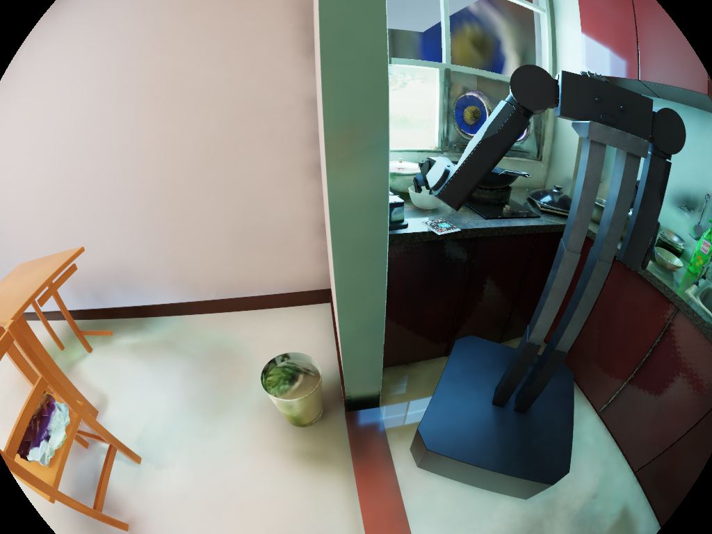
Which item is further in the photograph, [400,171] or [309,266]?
[309,266]

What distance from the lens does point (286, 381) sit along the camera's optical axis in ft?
3.218

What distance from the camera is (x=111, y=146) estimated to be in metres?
1.058

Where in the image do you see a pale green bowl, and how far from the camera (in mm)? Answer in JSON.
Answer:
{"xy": [658, 251], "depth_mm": 711}

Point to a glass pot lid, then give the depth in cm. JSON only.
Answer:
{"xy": [561, 199], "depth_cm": 110.5}

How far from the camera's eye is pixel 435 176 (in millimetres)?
738

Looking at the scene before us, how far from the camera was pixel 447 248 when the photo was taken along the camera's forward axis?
39.98 inches

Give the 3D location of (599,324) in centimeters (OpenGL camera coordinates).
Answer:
(117.8, -27.7, -95.2)

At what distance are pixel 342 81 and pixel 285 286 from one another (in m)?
1.400

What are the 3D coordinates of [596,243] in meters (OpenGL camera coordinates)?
(0.602, 0.060, -0.506)

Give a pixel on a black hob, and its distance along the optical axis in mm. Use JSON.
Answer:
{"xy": [495, 213], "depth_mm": 1070}

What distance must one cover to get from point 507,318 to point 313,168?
130.1 cm

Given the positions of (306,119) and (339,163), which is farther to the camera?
(306,119)

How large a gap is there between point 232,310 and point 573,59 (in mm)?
2768

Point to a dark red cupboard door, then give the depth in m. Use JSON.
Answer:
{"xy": [624, 413], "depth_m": 0.713}

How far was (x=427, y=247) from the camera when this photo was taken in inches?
39.34

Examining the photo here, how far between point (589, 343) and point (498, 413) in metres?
0.700

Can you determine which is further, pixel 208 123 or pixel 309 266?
pixel 309 266

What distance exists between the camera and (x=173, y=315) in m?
1.701

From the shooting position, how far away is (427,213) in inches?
42.67

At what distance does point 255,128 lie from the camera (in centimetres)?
122.0
